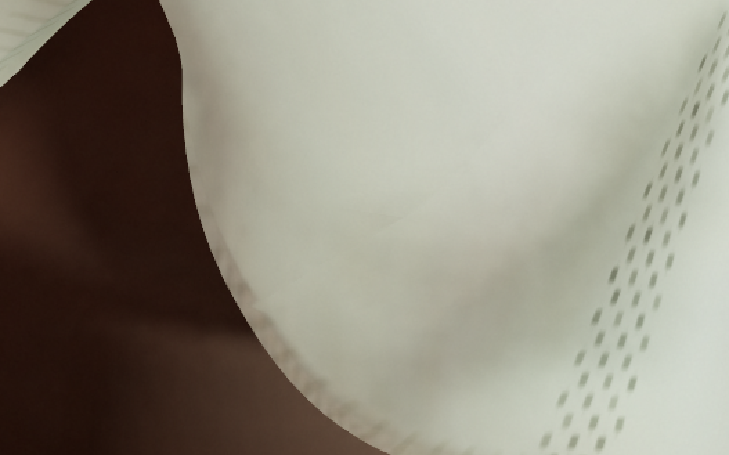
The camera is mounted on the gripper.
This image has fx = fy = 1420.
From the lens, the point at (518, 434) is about 7.8in away.
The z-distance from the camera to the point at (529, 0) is 5.3in.
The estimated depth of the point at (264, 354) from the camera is 12.3in.
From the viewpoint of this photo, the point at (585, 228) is 7.1in away.
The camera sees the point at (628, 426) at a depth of 8.4in.
